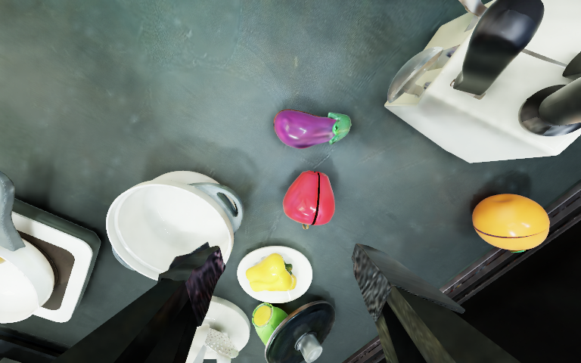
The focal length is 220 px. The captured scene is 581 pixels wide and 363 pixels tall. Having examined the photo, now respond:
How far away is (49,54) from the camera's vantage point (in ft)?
0.639

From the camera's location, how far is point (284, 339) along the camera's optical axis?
0.901 ft

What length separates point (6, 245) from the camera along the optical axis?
20.3cm

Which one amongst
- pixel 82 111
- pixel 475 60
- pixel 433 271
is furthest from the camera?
pixel 433 271

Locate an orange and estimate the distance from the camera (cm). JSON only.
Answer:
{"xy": [492, 220], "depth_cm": 22.1}

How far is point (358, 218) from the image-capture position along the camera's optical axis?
0.264 m

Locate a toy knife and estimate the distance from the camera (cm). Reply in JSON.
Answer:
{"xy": [485, 55], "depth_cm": 7.5}

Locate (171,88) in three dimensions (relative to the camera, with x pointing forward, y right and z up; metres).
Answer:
(0.206, -0.114, 0.089)

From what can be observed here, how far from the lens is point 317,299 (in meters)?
0.318

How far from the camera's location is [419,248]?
11.12 inches

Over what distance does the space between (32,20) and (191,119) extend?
0.147 m

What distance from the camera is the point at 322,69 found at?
0.201 meters

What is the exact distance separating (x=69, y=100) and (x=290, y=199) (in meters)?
0.235

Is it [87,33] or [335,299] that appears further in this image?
[335,299]

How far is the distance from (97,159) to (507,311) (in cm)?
49.8

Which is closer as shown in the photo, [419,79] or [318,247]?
[419,79]

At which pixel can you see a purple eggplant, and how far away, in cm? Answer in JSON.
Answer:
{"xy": [306, 128], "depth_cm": 18.9}

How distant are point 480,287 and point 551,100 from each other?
0.304 metres

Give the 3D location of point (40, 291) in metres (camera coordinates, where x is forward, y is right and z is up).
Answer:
(0.223, -0.259, -0.114)

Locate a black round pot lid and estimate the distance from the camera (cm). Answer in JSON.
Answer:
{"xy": [313, 324], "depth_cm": 29.3}

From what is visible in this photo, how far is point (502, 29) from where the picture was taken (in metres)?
0.062
